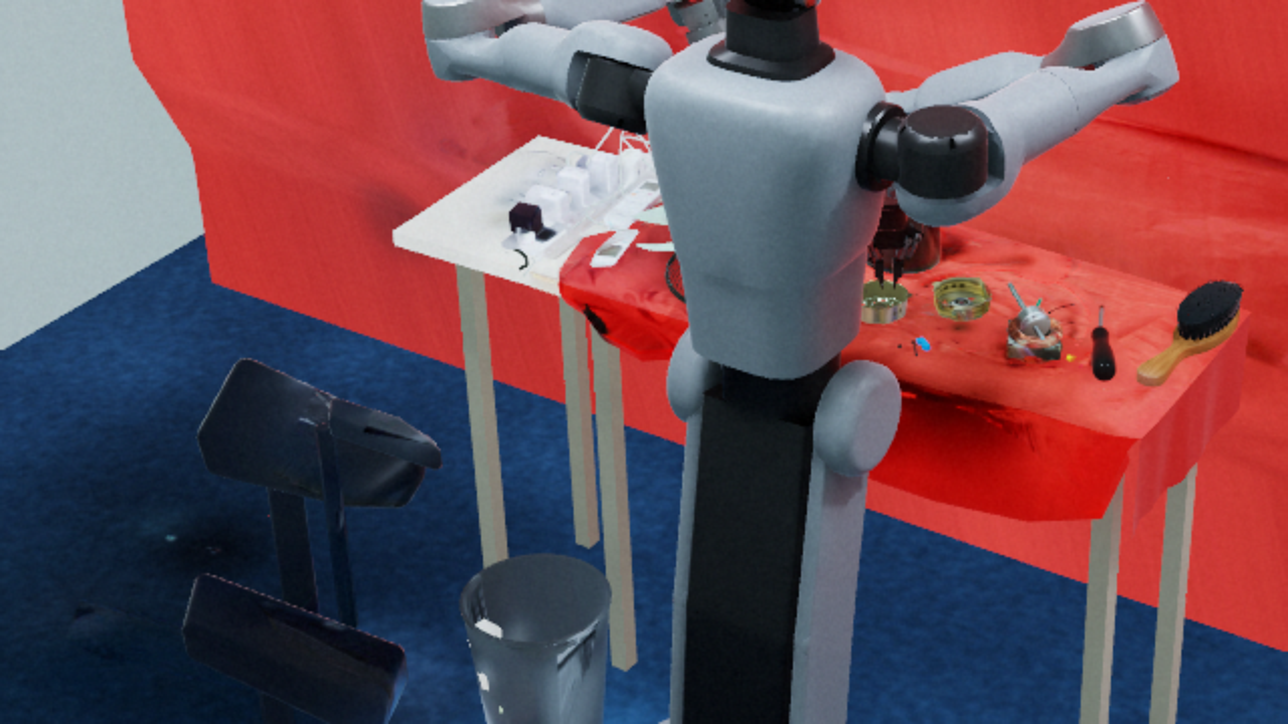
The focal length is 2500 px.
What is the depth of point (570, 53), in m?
3.032
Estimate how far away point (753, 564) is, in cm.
312.3
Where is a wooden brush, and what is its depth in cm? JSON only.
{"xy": [1214, 308], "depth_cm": 338.8}
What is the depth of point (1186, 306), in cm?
339.7
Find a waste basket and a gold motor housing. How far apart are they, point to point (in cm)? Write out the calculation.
Waste basket: at (512, 620), depth ≈ 394.9 cm
Gold motor housing: at (981, 304), depth ≈ 348.1 cm
Gap in the image plane ≈ 83.5 cm
Depth gap = 394.9 - 348.1 = 46.8 cm
Total distance = √(gap in the image plane² + depth gap²) = √(83.5² + 46.8²) = 95.7 cm
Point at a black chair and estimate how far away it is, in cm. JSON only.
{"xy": [333, 668], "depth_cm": 381.5}
